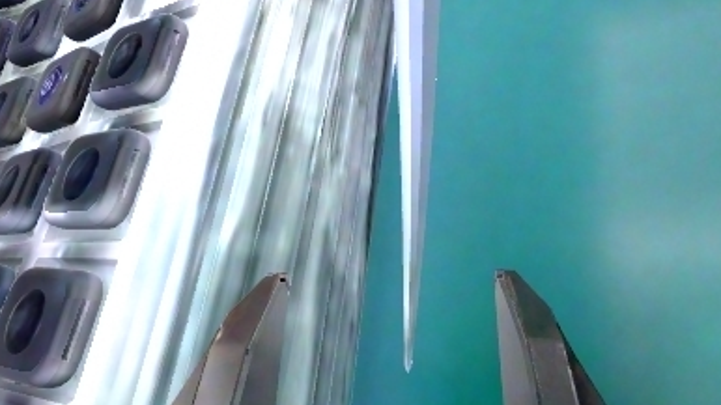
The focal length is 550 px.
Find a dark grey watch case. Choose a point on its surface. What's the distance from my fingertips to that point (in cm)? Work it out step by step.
Where the fingertips would meet: pixel (396, 275), depth: about 13.7 cm
Dark grey watch case: pixel (70, 75), depth: about 26.4 cm
Ahead = object depth - fingertip depth = 26.4 - 13.7 = 12.7 cm
Right of the fingertips: about -16.2 cm
Down from the fingertips: about -7.3 cm
Total distance = sqrt(ahead^2 + right^2 + down^2) = sqrt(12.7^2 + (-16.2)^2 + (-7.3)^2) = 21.8 cm
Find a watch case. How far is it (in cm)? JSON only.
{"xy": [60, 327], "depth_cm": 18.8}
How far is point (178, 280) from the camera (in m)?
0.20
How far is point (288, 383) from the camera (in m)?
0.23
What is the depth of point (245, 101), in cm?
24.2
